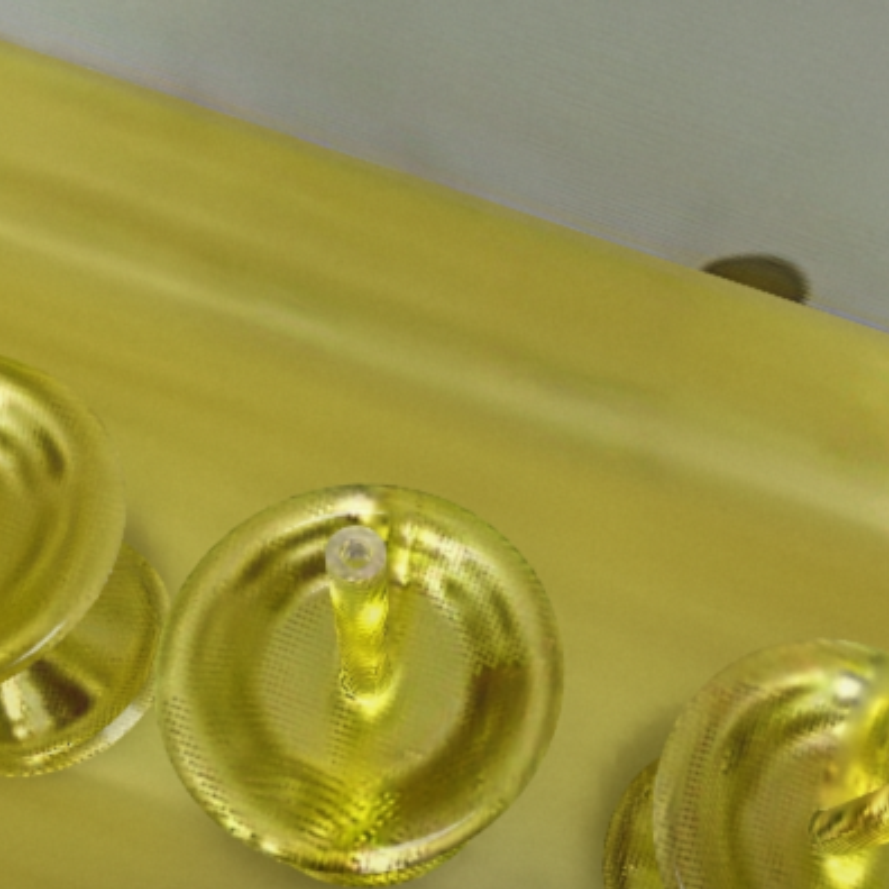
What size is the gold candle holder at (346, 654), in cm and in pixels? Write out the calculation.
Actual size ~ 7.2 cm
Edges: (215, 822), (502, 535)
Size in the image = sqrt((502 - 215)**2 + (822 - 535)**2) = 406 px
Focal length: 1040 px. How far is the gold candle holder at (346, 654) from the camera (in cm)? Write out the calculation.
Distance = focal length * actual size / size in the image = 1040 * 7.2 / 406 = 18.4 cm
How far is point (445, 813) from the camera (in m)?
0.180
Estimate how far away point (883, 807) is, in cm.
16.8
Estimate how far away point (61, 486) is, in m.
0.198
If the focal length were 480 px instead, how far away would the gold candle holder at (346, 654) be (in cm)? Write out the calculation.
Distance = focal length * actual size / size in the image = 480 * 7.2 / 406 = 8.5 cm
